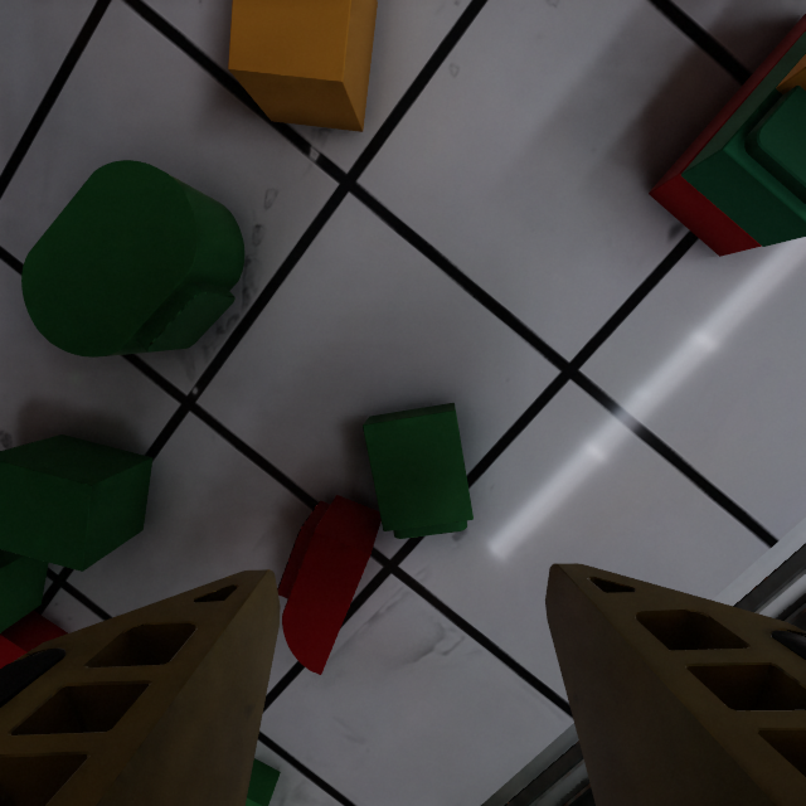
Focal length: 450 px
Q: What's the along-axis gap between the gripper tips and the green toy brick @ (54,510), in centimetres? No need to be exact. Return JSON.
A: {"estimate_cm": 5}
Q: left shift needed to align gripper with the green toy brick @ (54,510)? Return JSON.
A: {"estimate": true}
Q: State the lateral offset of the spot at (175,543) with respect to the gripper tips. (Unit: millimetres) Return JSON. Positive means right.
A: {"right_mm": -93}
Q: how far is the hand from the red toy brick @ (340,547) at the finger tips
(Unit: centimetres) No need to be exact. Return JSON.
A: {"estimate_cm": 5}
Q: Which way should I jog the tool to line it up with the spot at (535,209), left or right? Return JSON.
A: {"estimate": "right"}
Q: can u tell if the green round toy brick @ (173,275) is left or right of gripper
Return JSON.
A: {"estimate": "left"}
